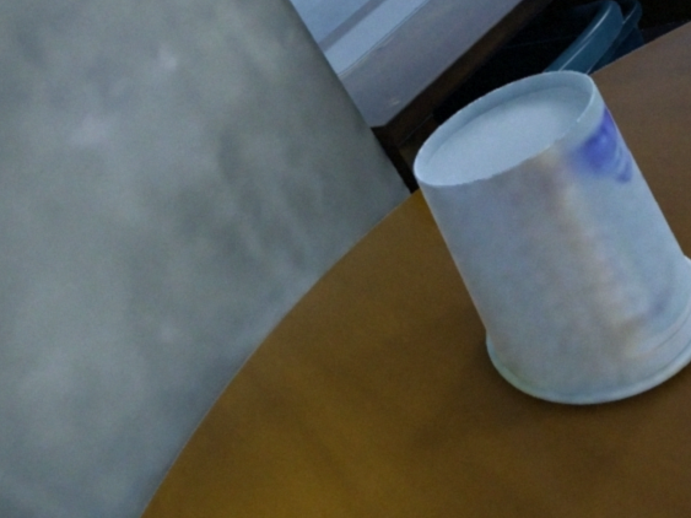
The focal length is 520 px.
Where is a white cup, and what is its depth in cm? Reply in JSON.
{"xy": [571, 192], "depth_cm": 12.1}
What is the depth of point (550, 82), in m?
0.146
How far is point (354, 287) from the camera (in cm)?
27.0
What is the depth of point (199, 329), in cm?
27.5
